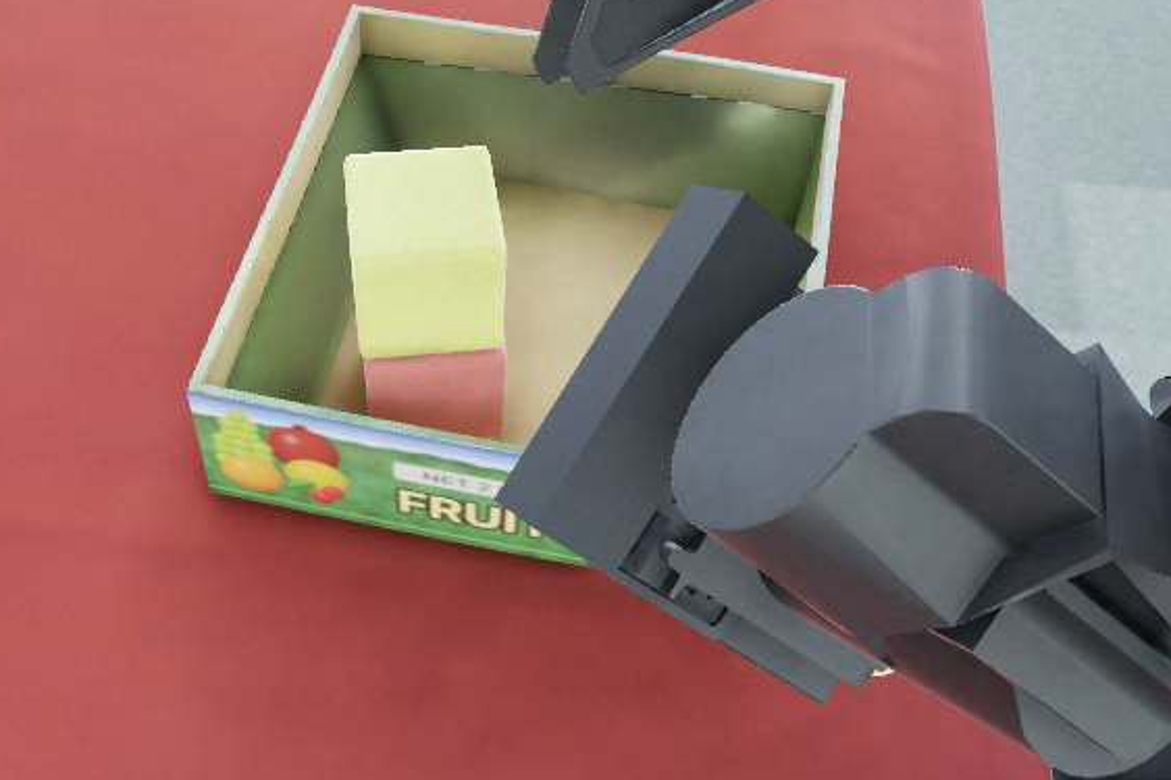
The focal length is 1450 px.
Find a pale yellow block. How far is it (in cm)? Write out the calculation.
Pixel: (400, 269)
Opposite edges: (420, 150), (436, 353)
Span in the image = √((436 − 420)² + (353 − 150)²) = 204 px
Real span ≈ 8.3 cm
Depth = focal length × real span ÷ span in the image = 1450 × 8.3 ÷ 204 = 59.0 cm
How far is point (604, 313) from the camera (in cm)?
70.6
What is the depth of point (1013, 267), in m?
1.773
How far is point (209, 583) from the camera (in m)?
0.622
